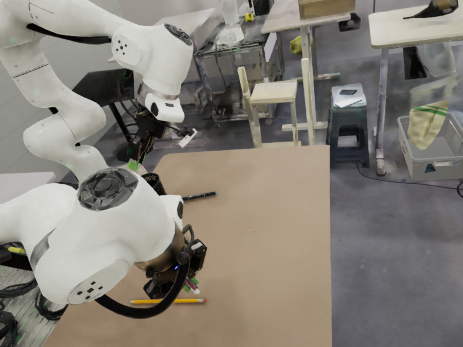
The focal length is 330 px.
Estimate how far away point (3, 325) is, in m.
0.948
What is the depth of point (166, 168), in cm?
114.8
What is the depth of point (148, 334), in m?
0.674
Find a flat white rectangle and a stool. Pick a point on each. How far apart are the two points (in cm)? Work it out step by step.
Flat white rectangle: at (357, 99), depth ~ 206.2 cm
Stool: at (353, 115), depth ~ 209.5 cm
Gap across the image ~ 9.8 cm
Depth gap = 209.5 - 206.2 = 3.3 cm
Total distance = sqrt(gap across the image**2 + depth gap**2) = sqrt(9.8**2 + 3.3**2) = 10.3 cm
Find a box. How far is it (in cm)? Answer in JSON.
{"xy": [418, 160], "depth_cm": 194.7}
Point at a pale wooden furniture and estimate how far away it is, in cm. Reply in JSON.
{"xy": [268, 93], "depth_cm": 194.1}
